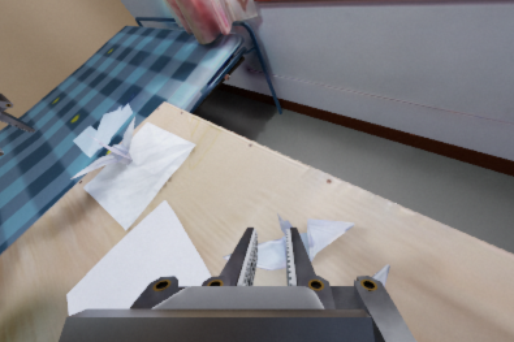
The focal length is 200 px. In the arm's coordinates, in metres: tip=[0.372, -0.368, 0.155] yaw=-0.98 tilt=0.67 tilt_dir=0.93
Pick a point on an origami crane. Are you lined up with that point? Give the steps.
Origami crane: pixel (322, 229)
Spot straight below the gripper: (304, 262)
Offset right in the picture ≈ 0.028 m
Offset up in the picture ≈ 0.031 m
Picture right, in the arm's axes = (cos(yaw), sin(yaw)) = (cos(-0.98), sin(-0.98)) = (0.557, -0.830)
Picture up, in the arm's axes = (-sin(yaw), cos(yaw)) = (0.830, 0.557)
Move = offset right · picture right + offset up · picture up = 0.028 · (0.557, -0.830) + 0.031 · (0.830, 0.557) = (0.041, -0.006) m
New position = tip + move = (0.372, -0.368) + (0.041, -0.006) = (0.413, -0.374) m
Length of the move = √(0.041² + (-0.006)²) = 0.041 m
Lined up (within 0.02 m)? 0.041 ≥ 0.02, so no
